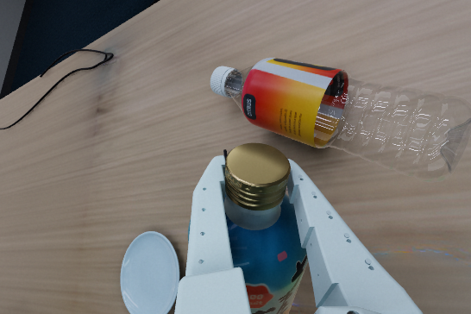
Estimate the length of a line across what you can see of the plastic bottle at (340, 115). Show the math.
Actual size ~ 18.5 cm
Opposite edges: (224, 89), (467, 144)
Apparent size = sqrt((467 - 224)**2 + (144 - 89)**2) = 249 px
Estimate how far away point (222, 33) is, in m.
0.359
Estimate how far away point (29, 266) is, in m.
0.430
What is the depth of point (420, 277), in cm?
18.7
